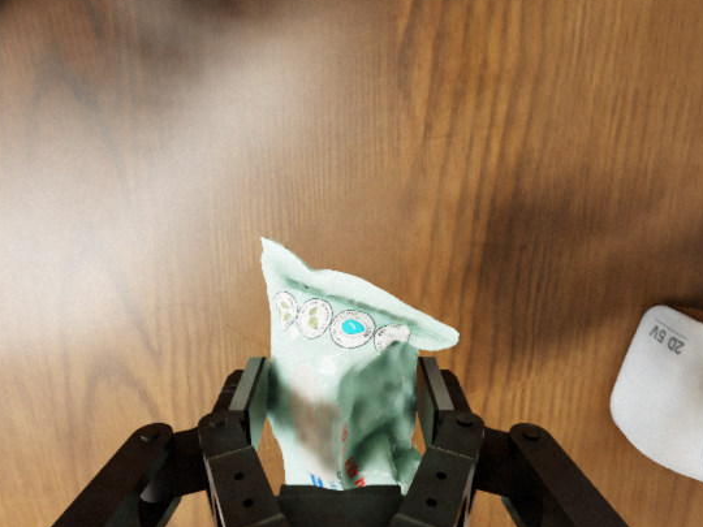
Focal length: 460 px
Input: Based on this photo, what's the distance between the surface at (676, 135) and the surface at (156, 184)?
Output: ~32.6 cm
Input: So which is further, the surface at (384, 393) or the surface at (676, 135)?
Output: The surface at (676, 135)
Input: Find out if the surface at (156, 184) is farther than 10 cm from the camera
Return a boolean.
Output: True
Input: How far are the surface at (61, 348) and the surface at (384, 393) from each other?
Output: ~29.2 cm
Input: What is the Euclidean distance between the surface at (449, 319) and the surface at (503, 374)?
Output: ~5.7 cm
